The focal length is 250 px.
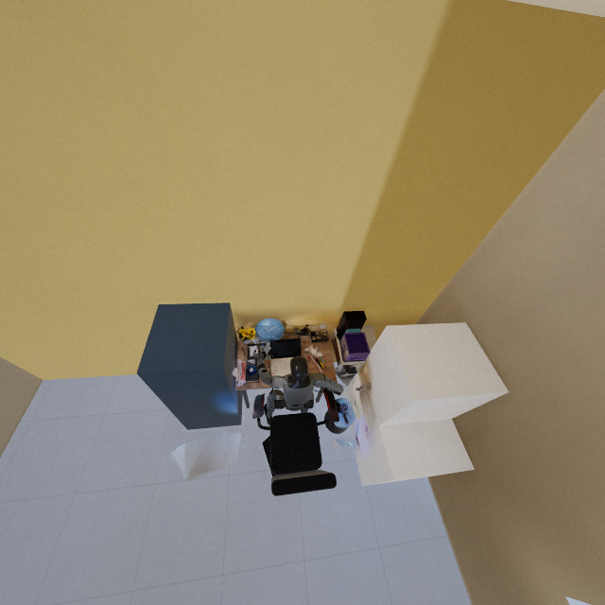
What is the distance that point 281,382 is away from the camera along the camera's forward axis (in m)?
1.62

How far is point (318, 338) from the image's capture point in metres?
2.21

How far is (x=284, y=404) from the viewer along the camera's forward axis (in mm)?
1911

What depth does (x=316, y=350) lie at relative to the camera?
215.7 centimetres

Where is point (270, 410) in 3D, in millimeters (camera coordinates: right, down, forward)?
(-294, 1004, 2288)

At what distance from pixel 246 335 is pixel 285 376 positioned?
585 mm

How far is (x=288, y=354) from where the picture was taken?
208.8 cm

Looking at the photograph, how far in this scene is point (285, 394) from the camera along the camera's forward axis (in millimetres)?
1647

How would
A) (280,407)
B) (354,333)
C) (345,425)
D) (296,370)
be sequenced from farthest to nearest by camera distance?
(345,425)
(354,333)
(280,407)
(296,370)

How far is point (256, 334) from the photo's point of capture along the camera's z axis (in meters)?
2.11

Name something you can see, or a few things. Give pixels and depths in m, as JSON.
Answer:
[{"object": "light blue clock", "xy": [275, 333], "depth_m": 2.155}, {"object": "black box", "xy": [345, 322], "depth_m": 2.030}]

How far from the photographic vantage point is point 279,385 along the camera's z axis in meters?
1.62

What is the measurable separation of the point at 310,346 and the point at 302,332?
14.8 centimetres

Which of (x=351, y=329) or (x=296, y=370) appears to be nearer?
(x=296, y=370)

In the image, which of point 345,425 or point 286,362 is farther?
point 345,425

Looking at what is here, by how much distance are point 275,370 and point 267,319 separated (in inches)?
16.46

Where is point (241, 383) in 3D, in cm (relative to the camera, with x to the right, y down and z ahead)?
(-46.6, 61.8, 188.7)

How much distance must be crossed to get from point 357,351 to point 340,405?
23.40 inches
